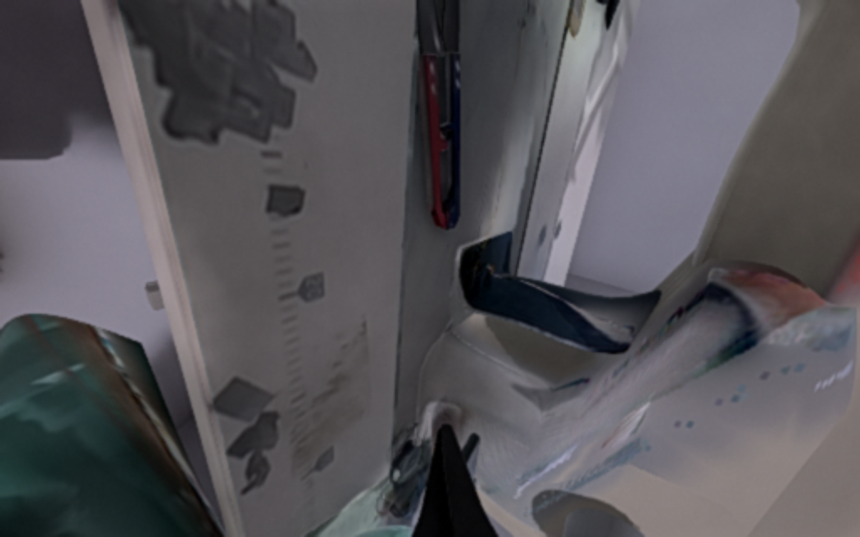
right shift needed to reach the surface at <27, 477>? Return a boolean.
false

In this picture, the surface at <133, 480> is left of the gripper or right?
left

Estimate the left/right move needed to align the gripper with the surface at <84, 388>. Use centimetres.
left 19.8 centimetres

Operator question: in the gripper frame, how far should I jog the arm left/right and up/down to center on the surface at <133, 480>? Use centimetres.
left 15.0 centimetres / down 5.6 centimetres

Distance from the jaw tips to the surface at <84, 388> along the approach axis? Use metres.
0.049 metres

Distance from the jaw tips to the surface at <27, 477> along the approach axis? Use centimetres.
2.2 centimetres

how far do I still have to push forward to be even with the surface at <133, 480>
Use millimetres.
14 millimetres

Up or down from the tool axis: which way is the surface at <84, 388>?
down

